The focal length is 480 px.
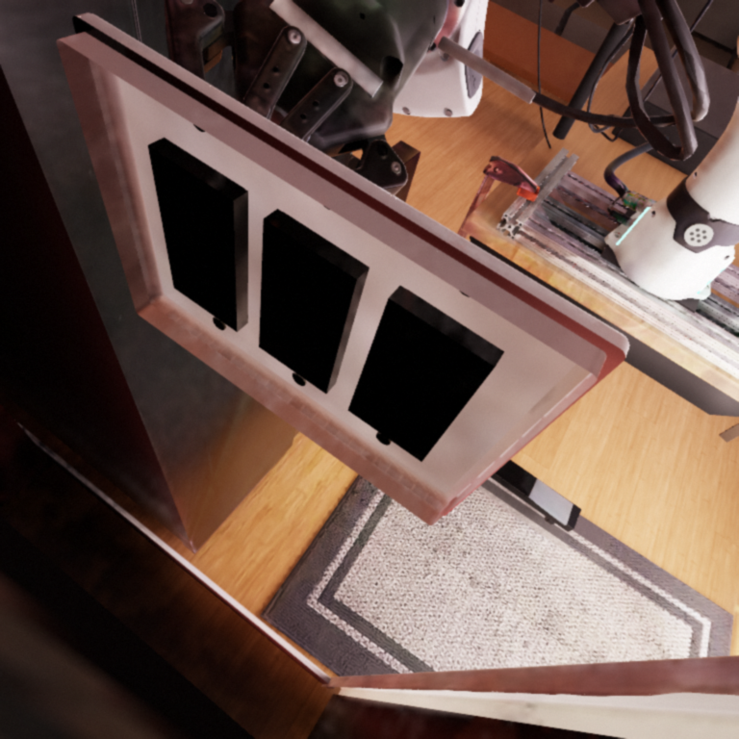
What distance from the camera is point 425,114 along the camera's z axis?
0.318 metres

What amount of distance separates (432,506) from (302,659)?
3.346 ft

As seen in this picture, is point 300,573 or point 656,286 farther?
point 300,573

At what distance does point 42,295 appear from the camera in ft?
1.553

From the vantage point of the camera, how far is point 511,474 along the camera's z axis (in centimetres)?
132.0

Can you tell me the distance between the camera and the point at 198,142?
0.486 feet

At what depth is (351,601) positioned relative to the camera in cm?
119.5

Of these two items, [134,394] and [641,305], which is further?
[641,305]

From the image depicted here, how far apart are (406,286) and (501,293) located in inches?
1.36

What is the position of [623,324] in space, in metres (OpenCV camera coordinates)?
(0.424, -0.075, 0.806)

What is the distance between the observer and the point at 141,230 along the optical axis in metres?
0.200

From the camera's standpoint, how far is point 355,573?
4.047 feet

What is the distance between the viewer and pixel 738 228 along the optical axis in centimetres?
66.7

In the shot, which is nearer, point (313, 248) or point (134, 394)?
point (313, 248)

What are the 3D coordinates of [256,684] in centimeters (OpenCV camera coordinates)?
(-25.1, 70.0, 107.1)

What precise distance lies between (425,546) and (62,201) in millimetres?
1213

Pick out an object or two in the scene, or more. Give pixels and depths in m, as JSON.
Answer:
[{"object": "light switch plate", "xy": [336, 341], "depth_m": 0.164}]

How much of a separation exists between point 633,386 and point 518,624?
1013 millimetres
